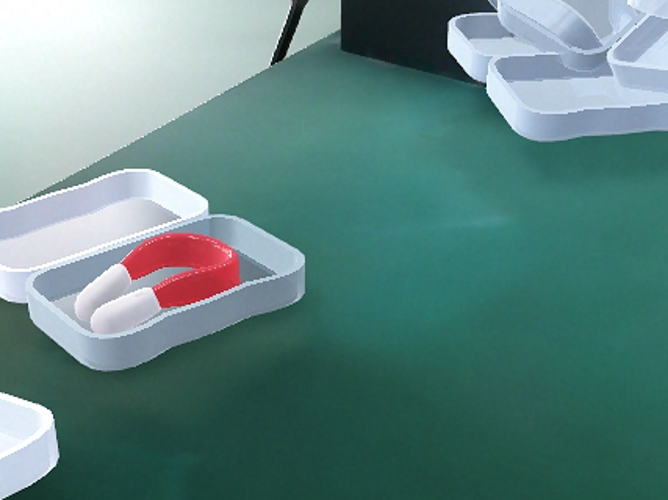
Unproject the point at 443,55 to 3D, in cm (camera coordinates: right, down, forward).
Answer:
(3.6, -6.5, 45.1)

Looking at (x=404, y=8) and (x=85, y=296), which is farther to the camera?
(x=404, y=8)

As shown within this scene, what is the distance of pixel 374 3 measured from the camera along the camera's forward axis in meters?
0.465

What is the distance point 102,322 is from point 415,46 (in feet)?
0.658

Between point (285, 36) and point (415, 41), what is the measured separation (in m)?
0.104

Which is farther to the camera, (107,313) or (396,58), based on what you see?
(396,58)

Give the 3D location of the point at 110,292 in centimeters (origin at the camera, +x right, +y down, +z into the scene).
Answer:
(-5.0, 1.0, 30.4)

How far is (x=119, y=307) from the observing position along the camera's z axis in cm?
29.4

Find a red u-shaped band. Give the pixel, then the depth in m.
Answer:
(186, 252), 0.319 m

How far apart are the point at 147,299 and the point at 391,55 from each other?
0.197 m

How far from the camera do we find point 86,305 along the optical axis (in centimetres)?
30.0

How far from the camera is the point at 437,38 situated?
0.451 meters

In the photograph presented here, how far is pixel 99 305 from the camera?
302 mm

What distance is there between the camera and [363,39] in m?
0.473

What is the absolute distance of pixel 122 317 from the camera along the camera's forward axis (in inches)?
11.62

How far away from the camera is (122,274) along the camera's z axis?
30.6 centimetres

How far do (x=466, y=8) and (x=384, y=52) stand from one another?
0.131ft
